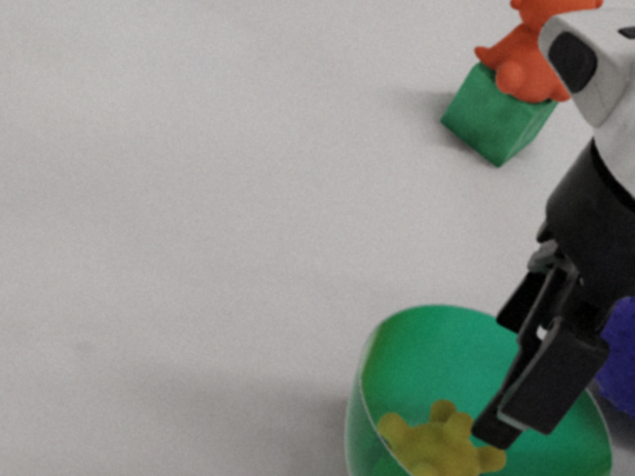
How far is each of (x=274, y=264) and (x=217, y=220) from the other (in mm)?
45

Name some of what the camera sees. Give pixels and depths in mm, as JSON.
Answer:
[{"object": "green block", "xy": [489, 112], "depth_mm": 1273}]

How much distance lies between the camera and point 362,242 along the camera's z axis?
118.0 cm

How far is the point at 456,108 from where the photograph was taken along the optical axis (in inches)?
50.64

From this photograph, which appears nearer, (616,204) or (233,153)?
(616,204)

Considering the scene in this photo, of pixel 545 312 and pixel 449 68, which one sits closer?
pixel 545 312

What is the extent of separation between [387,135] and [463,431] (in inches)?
12.50

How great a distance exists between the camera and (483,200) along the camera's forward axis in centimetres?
125.9

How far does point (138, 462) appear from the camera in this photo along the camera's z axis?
0.984 m

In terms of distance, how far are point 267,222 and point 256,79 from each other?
0.446 feet

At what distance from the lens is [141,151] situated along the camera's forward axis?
115.5cm

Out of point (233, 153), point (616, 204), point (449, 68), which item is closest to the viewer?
point (616, 204)

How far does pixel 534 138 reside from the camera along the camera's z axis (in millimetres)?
1332

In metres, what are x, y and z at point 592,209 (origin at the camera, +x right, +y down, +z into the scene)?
(0.129, -0.013, 0.879)

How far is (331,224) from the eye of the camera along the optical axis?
3.873 feet

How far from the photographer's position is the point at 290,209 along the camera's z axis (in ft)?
3.853

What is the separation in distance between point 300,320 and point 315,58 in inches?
10.00

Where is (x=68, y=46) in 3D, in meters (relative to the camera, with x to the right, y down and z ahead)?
(-0.161, -0.124, 1.197)
